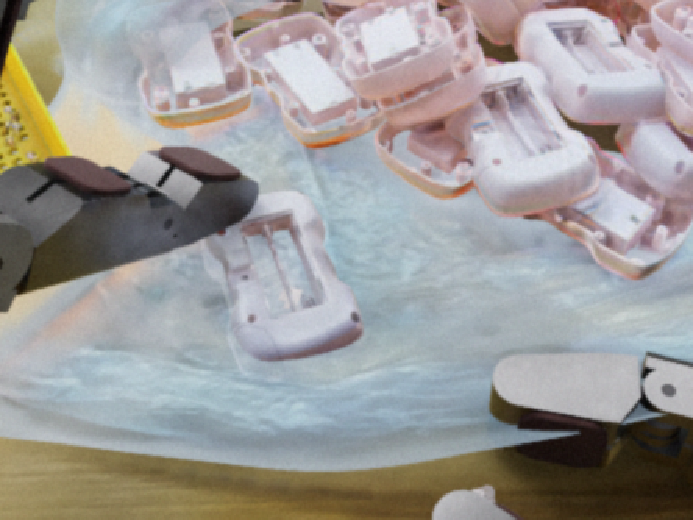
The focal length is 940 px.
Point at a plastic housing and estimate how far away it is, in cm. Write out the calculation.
Pixel: (512, 111)
Opposite edges: (473, 164), (563, 119)
Span in the image = sqrt((563 - 473)^2 + (164 - 119)^2) = 101 px
Actual span: about 4.7 cm
Depth = focal length * actual span / span in the image = 940 * 4.7 / 101 = 43.7 cm
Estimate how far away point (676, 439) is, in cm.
34.5
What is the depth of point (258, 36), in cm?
50.7
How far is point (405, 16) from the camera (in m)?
0.485
